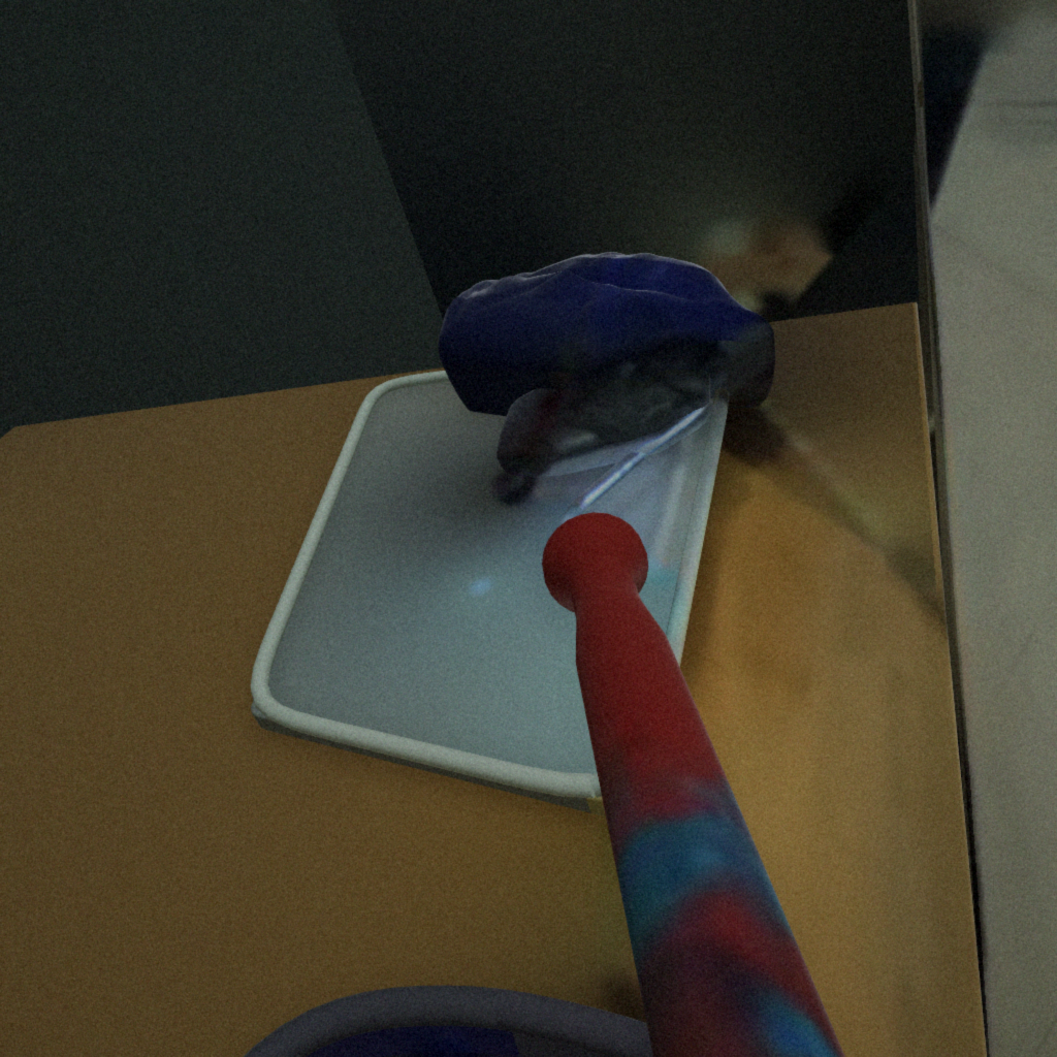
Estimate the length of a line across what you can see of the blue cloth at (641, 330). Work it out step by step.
Actual span ~ 14.3 cm
Edges: (438, 337), (772, 327)
Apparent span = sqrt((772 - 438)**2 + (337 - 327)**2) = 334 px
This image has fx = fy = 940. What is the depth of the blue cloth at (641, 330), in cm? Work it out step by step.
Distance = focal length * actual span / apparent span = 940 * 14.3 / 334 = 40.2 cm
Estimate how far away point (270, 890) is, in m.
0.254
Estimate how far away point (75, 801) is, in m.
0.305
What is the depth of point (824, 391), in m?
0.374
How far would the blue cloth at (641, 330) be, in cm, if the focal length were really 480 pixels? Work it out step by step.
Distance = focal length * actual span / apparent span = 480 * 14.3 / 334 = 20.6 cm
